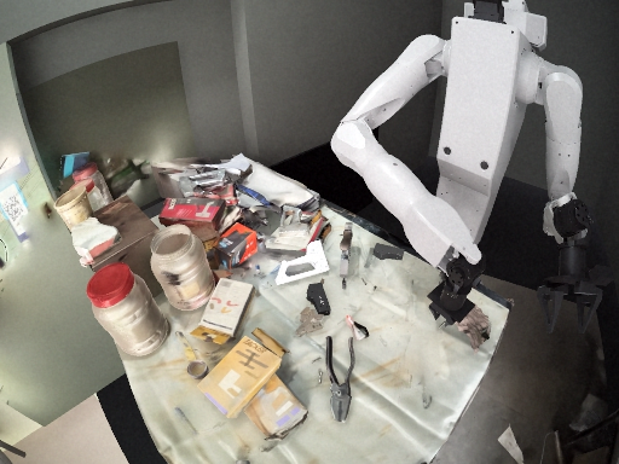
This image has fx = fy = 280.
is the yellow box near <219, 384> behind the point at <476, 317> depth-wise
A) No B) Yes
-> A
What depth would a depth sensor at the camera report for the jar near <136, 312>?
A) 53.2 cm B) 107.3 cm C) 26.4 cm
-> A
Camera-to-worn cardboard box near <278, 410> range?
A) 28.3 cm B) 16.6 cm C) 48.3 cm
-> C
